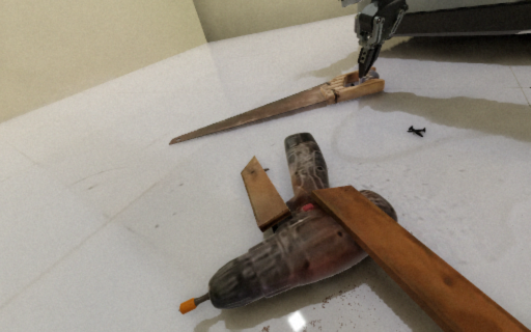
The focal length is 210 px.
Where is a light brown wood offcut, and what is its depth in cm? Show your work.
Location: (262, 197)
Edges: (249, 200), (273, 184)
Size in the image = √((273 - 249)² + (200 - 184)²) = 29 px
Actual size ≈ 3.4 cm
Distance from the camera = focal length · actual size / size in the image = 210 · 3.4 / 29 = 24.6 cm
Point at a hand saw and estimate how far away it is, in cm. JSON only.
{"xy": [334, 92], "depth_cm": 45.3}
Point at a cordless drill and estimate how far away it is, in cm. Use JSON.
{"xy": [299, 241], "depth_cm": 17.4}
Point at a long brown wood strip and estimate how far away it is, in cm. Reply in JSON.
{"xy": [409, 254], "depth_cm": 14.7}
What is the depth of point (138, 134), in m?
0.59
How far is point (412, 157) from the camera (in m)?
0.29
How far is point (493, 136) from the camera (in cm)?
28.4
